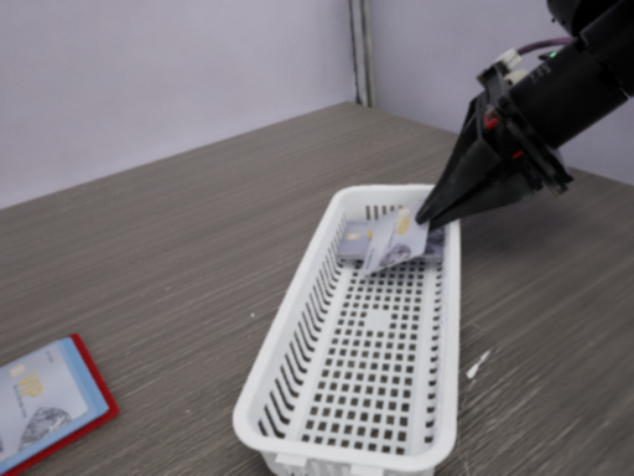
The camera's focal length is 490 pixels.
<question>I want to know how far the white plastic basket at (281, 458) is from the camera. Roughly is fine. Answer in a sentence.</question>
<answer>The white plastic basket at (281, 458) appears at a camera distance of 22 centimeters.</answer>
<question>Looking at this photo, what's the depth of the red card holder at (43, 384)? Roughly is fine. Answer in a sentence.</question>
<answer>Looking through the camera, the red card holder at (43, 384) is about 33 centimeters away.</answer>
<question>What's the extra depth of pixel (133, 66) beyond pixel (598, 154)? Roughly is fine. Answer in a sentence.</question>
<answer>The distance from the camera to pixel (133, 66) minus the distance to pixel (598, 154) comes out to 12 centimeters.</answer>
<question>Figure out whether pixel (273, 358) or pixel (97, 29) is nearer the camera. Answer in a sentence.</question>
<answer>Of pixel (97, 29) and pixel (273, 358), the camera is closer to pixel (273, 358).</answer>
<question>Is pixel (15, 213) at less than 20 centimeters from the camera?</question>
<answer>No.</answer>
